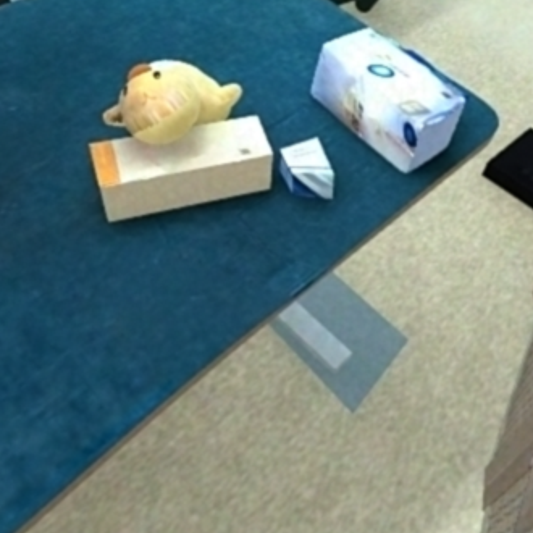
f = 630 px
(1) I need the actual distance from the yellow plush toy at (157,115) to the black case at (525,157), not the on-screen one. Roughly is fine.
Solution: I get 1.4 m.
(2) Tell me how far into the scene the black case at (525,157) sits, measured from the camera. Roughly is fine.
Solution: Its depth is about 1.9 m.
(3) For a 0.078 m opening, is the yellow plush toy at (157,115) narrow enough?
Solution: no
